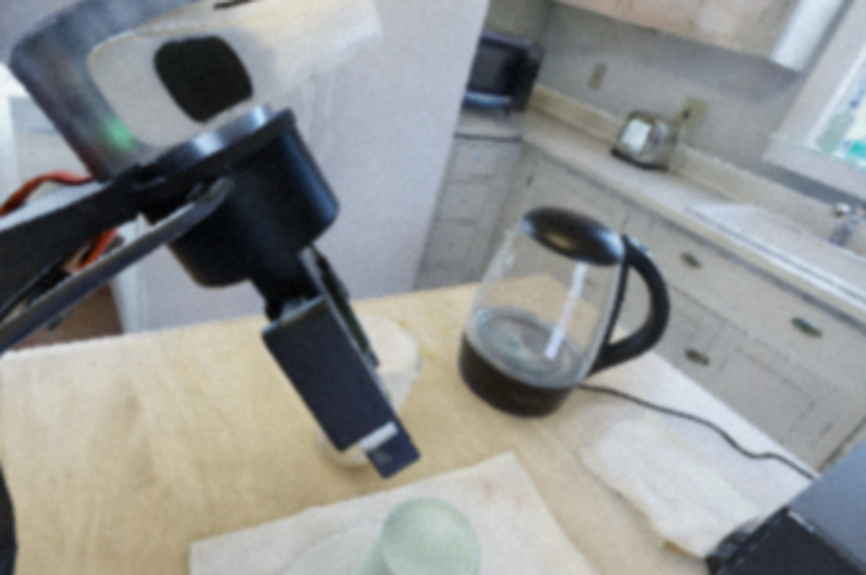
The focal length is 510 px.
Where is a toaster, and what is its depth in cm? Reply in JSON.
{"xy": [655, 133], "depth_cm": 194.5}
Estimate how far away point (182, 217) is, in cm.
13.4
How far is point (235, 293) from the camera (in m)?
1.54
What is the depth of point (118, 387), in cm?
46.5
